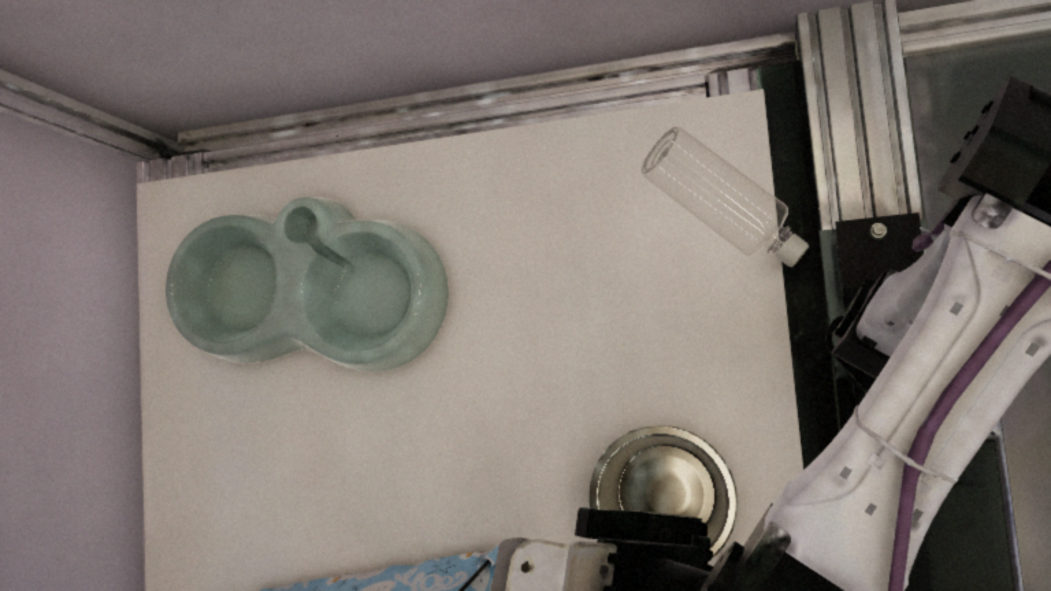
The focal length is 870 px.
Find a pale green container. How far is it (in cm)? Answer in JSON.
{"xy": [263, 300], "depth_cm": 95.1}
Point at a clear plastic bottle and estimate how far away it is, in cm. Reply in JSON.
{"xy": [683, 160], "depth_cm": 79.6}
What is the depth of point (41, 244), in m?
0.894
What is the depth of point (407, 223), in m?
0.924
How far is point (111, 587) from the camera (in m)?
0.941
